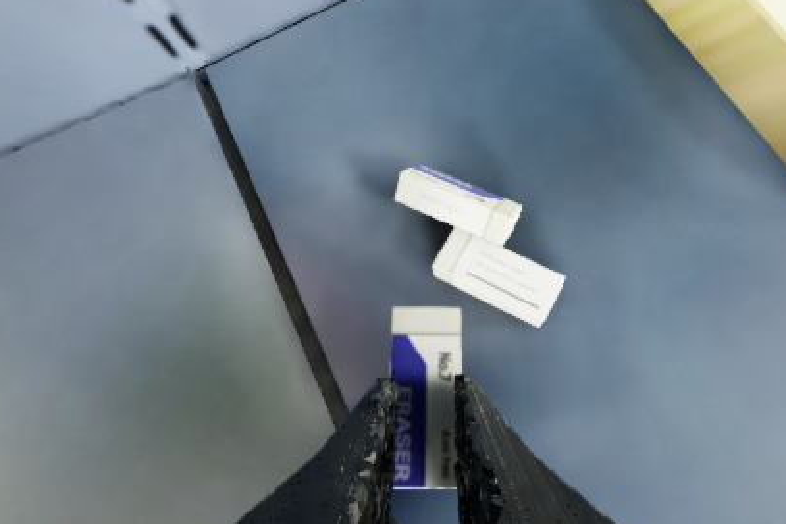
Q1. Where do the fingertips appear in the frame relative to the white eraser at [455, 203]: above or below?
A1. Below.

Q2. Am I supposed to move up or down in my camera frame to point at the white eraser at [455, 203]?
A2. Up.

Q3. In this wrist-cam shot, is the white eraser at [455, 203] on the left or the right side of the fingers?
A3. Right.

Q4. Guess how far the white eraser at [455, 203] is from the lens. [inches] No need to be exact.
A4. About 5 inches.

